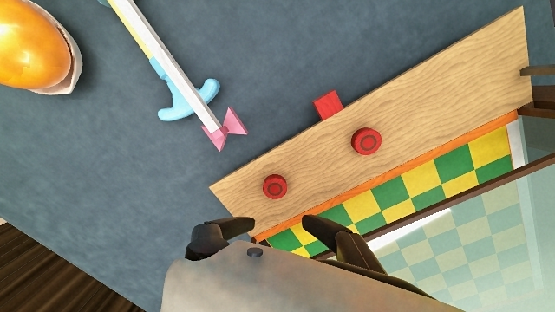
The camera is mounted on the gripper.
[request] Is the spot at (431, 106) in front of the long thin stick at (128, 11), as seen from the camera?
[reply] nope
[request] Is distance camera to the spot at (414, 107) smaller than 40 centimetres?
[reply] yep
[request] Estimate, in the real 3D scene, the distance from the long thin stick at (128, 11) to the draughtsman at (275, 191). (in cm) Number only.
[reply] 17.8
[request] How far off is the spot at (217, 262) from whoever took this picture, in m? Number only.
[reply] 0.063
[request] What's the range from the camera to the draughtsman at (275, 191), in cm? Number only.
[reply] 19.3
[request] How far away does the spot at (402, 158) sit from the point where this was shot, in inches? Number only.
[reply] 7.5
